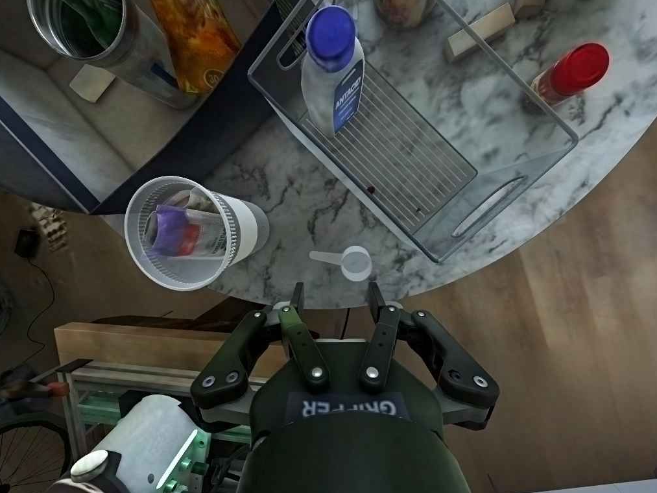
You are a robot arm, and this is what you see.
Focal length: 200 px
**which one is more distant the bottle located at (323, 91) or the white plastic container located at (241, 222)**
the white plastic container

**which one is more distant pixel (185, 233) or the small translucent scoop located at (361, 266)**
the small translucent scoop located at (361, 266)

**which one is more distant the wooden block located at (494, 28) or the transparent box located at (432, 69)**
the wooden block

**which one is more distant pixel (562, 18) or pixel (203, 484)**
pixel (203, 484)

